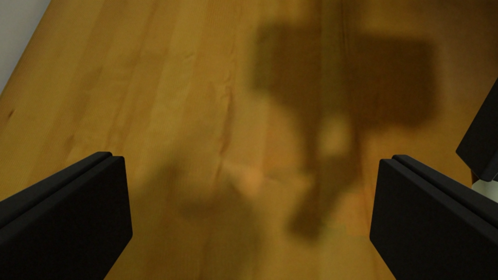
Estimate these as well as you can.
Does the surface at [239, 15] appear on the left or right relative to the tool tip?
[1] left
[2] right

1

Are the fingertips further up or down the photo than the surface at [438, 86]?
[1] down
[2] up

1

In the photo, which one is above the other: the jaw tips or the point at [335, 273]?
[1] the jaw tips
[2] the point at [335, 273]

1

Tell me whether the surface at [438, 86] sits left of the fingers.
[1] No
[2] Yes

1

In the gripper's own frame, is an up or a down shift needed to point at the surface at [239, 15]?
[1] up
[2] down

1

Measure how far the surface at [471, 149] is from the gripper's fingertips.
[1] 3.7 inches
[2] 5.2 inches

1

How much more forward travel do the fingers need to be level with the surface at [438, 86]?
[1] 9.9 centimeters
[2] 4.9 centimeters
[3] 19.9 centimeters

3

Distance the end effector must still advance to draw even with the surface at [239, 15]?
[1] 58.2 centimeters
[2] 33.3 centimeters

2

